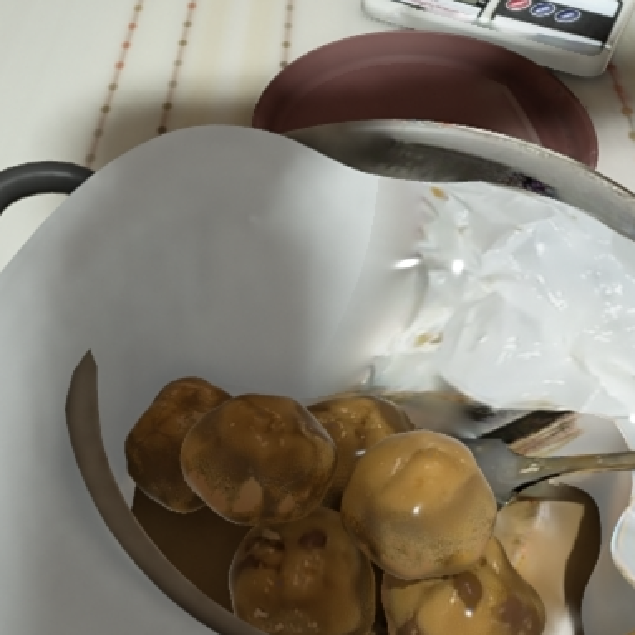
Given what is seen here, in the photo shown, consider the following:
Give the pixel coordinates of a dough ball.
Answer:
[423,496]

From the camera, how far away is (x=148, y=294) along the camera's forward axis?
287 mm

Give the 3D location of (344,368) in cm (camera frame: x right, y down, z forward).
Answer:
(0.9, 1.8, 29.7)

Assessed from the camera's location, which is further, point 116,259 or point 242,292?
point 242,292

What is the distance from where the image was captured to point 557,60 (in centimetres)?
50.2

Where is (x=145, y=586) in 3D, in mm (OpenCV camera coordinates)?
(-43, 66, 213)

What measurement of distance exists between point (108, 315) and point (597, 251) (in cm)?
16.4

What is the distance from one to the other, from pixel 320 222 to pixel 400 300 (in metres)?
0.039

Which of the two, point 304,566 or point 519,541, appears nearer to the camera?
point 304,566

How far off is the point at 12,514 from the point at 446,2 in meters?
0.430

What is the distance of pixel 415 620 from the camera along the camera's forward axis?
247mm

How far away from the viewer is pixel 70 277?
0.262m

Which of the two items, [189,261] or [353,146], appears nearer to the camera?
[189,261]

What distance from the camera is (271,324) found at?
29.8 cm

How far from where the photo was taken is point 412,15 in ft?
1.726

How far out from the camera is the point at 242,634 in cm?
20.6

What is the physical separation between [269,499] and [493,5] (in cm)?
39.3

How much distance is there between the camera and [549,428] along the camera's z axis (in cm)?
27.5
